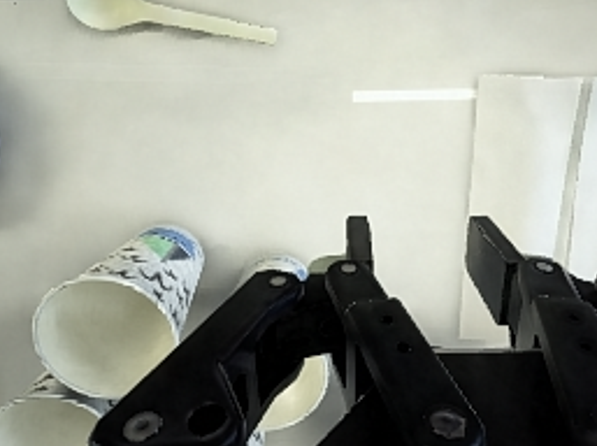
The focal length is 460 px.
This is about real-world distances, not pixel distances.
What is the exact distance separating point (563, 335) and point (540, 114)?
0.300 metres

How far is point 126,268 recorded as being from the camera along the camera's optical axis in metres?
0.309

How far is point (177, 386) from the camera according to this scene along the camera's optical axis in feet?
0.289

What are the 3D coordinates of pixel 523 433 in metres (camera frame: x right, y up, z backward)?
(0.037, -0.034, -0.075)

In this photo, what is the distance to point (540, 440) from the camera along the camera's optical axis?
7.4cm

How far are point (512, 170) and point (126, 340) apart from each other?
321mm

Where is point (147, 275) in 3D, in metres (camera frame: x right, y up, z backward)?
(-0.093, -0.031, -0.311)

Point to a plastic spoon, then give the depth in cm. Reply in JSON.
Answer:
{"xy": [119, 3], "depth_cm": 33.1}

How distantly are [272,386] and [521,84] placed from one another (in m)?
0.308

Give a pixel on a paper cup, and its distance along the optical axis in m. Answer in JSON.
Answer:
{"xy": [145, 310], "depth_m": 0.392}

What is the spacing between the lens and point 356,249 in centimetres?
13.9

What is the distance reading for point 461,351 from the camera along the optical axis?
0.096 m

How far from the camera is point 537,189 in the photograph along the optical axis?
35.5cm

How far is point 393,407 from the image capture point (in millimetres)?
77

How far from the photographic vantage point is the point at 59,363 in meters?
0.322
